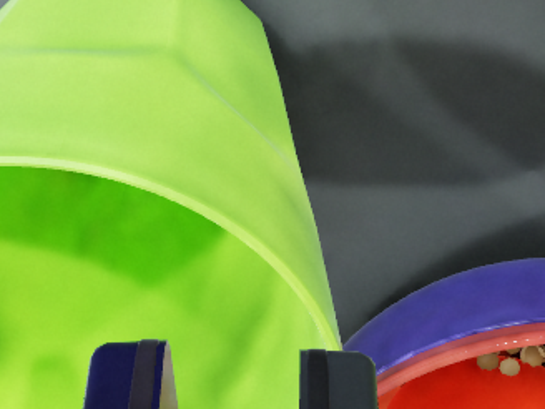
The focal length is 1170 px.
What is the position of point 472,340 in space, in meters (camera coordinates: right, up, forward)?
(0.042, -0.028, 0.242)

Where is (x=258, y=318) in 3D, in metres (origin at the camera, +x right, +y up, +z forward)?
(-0.003, -0.021, 0.217)

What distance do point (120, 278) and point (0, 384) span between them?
0.123 feet

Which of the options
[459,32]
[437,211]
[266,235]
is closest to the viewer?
[266,235]

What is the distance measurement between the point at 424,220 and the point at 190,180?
14.1 cm

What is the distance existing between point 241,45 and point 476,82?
0.066 metres

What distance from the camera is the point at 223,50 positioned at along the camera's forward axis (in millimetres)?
208

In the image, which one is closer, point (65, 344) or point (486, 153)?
point (65, 344)

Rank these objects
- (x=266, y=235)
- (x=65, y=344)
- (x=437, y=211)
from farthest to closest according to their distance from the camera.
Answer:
(x=437, y=211)
(x=65, y=344)
(x=266, y=235)

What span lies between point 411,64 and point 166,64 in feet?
0.307

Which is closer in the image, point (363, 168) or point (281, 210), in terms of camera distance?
point (281, 210)

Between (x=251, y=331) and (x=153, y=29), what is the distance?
5.9 centimetres

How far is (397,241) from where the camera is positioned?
286 mm

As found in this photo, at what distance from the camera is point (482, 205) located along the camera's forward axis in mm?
279

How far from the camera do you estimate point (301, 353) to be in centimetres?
10.5

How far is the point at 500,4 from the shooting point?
0.251m

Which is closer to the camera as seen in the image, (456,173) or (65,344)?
(65,344)

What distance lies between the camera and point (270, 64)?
228 millimetres

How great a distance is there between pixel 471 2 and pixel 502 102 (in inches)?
1.01

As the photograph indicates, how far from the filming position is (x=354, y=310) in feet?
0.976

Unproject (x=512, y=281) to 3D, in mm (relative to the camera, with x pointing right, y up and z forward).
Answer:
(53, -17, 260)

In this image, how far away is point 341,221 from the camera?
283mm

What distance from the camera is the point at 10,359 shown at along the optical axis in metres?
0.222
